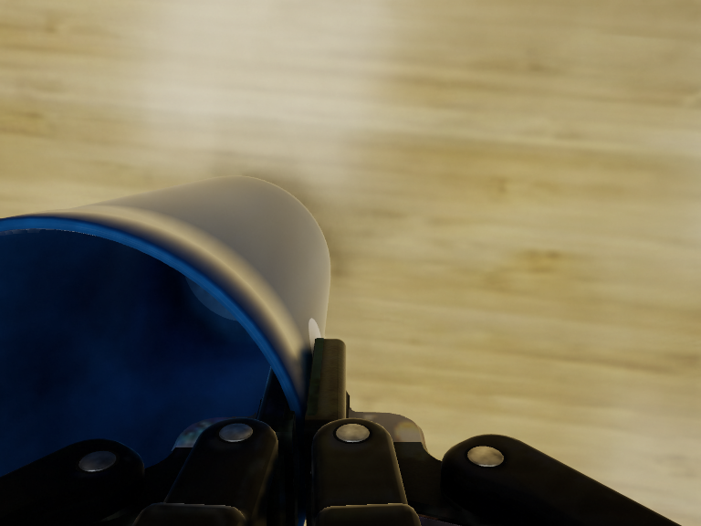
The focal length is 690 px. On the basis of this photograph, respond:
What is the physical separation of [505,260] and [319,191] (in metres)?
0.069

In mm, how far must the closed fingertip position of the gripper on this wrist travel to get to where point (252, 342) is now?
95

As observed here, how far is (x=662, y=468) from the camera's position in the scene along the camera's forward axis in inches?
9.98

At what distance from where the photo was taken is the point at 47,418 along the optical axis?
0.171 metres

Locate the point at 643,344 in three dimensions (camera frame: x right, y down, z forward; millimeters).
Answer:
(103, 29, 242)

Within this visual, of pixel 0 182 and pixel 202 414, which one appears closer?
pixel 202 414

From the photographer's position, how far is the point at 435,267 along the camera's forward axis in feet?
0.802

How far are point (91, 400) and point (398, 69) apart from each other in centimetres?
13.9

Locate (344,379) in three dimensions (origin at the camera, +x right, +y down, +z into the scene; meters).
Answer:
(-0.001, 0.021, 0.126)

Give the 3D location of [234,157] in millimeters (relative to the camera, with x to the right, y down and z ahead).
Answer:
(-41, -37, 243)

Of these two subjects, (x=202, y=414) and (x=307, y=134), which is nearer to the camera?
(x=202, y=414)

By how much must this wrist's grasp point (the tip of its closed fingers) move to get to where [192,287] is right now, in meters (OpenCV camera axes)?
(-0.046, -0.017, 0.090)

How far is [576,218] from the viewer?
23.4 cm

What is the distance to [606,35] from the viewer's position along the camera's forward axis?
8.59 inches

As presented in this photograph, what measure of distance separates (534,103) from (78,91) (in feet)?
0.514

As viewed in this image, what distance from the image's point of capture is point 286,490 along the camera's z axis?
111 millimetres

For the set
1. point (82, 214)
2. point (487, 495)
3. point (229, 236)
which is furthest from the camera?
point (229, 236)

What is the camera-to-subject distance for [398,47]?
0.227 metres

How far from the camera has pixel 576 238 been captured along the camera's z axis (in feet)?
0.774

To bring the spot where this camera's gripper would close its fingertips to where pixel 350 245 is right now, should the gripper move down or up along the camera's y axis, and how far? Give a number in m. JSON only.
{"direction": "up", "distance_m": 0.032}

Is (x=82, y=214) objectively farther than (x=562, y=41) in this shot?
No

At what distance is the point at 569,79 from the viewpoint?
0.732 feet

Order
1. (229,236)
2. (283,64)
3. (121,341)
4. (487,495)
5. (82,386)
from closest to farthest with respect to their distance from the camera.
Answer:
(487,495) < (229,236) < (82,386) < (121,341) < (283,64)

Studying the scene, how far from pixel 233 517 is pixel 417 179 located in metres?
0.174

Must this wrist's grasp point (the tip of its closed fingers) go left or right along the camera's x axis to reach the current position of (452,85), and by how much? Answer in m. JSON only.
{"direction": "right", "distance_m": 0.042}

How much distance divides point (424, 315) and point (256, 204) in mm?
94

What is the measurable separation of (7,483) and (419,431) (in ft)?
0.197
